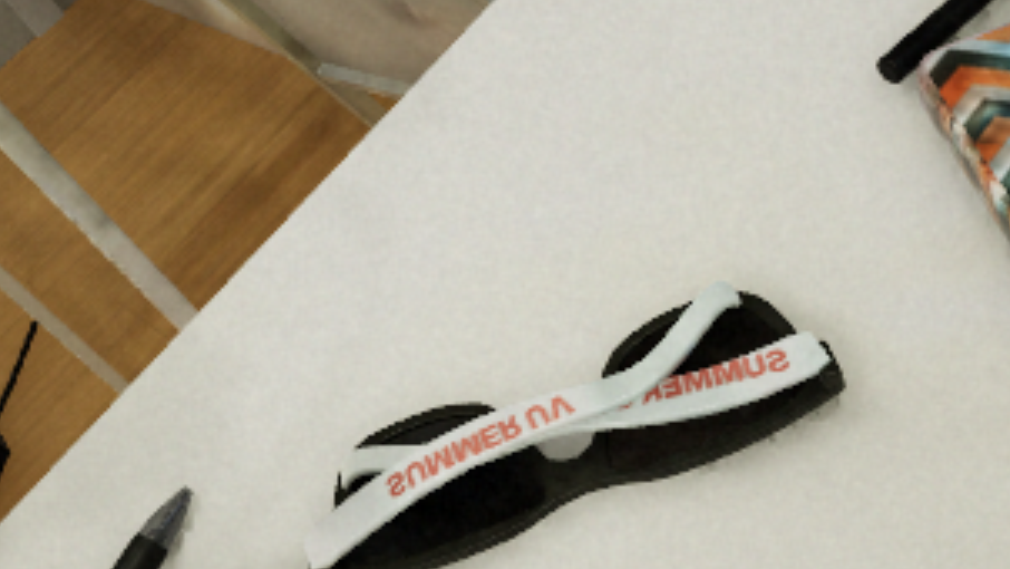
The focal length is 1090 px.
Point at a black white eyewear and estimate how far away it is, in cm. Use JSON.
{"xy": [449, 497], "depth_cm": 29.4}
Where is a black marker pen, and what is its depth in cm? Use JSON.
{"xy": [934, 38], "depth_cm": 33.0}
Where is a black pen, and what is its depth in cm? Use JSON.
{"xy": [168, 517], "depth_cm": 31.8}
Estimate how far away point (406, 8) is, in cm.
106.8
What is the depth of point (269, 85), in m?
1.75
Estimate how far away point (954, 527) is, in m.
0.25
